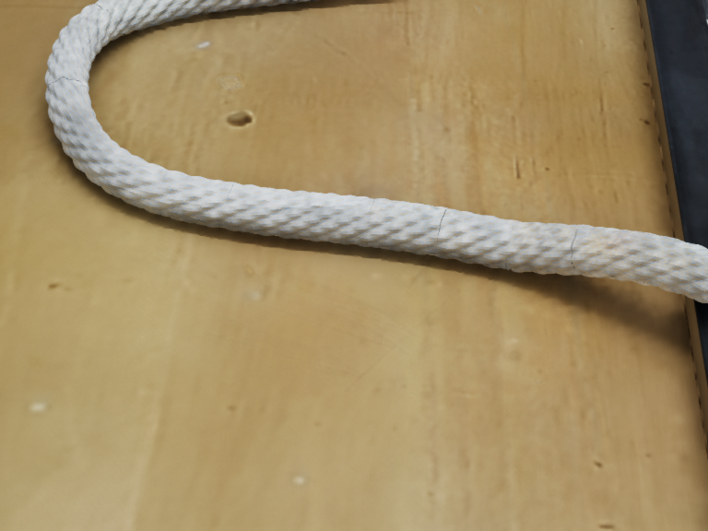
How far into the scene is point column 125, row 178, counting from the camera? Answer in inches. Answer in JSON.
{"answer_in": 21.9}
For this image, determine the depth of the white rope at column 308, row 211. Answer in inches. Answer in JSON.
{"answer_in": 21.2}
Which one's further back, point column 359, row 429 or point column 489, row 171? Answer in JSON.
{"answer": "point column 489, row 171"}
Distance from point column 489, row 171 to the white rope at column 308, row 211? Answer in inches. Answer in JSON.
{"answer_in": 3.1}
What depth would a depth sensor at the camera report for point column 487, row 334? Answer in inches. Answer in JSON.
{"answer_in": 20.1}
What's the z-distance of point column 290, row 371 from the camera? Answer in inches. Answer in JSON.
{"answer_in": 19.7}
